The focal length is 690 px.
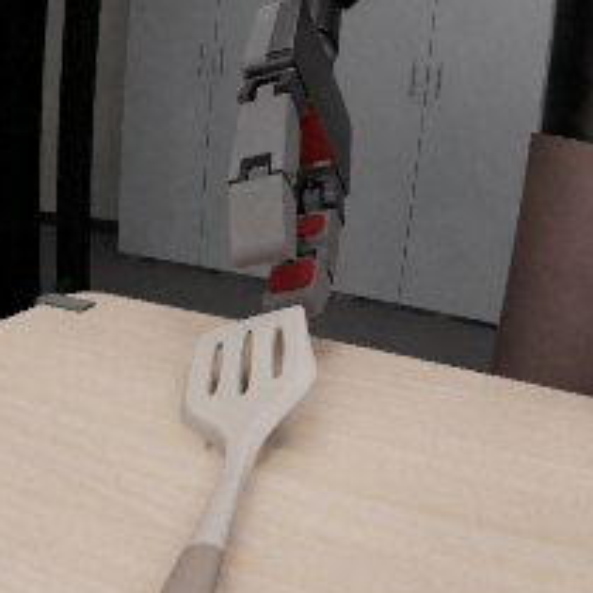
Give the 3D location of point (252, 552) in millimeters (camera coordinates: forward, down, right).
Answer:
(252, 99, -17)

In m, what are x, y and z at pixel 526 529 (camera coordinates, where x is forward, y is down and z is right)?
(0.281, 0.102, 0.103)

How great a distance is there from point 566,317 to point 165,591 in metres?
0.55

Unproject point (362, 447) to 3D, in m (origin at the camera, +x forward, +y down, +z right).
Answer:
(0.342, 0.077, 0.034)

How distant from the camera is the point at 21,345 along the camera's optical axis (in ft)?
1.39

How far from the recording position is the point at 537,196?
0.66 m

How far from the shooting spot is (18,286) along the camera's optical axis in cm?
167.3

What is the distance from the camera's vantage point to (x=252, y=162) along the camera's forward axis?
426mm

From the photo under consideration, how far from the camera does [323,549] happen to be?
258 mm

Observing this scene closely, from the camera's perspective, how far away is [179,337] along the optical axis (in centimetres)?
46.6

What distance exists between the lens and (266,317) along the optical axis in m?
0.39

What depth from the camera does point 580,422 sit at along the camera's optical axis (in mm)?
394

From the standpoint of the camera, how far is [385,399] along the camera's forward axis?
0.40 meters
